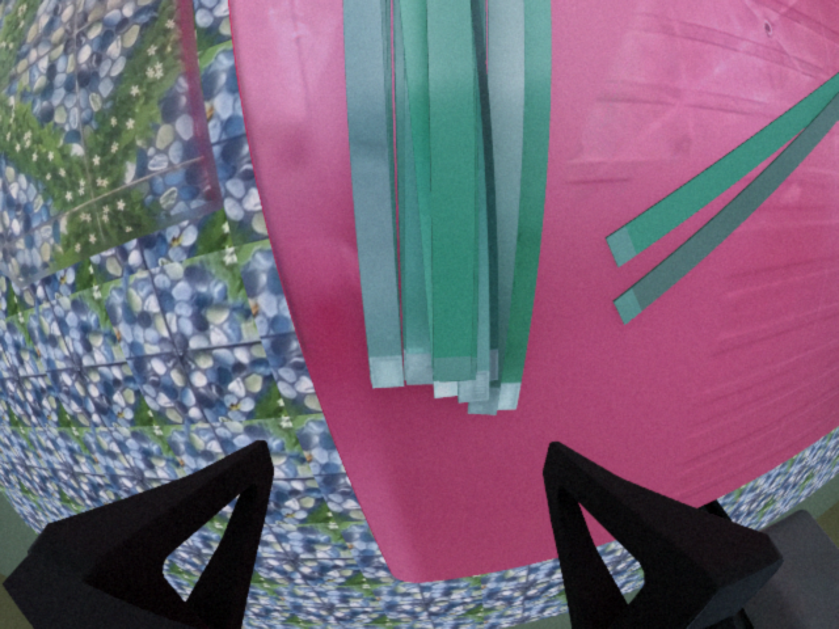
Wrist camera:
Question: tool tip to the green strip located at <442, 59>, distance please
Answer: about 15.0 centimetres

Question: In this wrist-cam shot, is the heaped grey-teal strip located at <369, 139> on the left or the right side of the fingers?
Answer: left

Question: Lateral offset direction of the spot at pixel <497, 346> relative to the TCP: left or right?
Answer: right

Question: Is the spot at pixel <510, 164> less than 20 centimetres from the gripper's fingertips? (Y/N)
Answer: Y

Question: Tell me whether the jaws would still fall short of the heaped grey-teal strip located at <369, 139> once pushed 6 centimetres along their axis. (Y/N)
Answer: Y

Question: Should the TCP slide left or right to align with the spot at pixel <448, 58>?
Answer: right

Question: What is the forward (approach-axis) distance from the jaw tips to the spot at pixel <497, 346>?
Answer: about 8.0 centimetres

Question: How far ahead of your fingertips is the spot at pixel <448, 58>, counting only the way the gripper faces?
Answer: about 6.9 centimetres

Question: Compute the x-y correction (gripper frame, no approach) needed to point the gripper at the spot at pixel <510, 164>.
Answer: right: 4.4 centimetres, up: 8.9 centimetres

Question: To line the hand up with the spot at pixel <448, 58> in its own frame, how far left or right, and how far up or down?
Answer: right: 1.6 centimetres, up: 13.3 centimetres

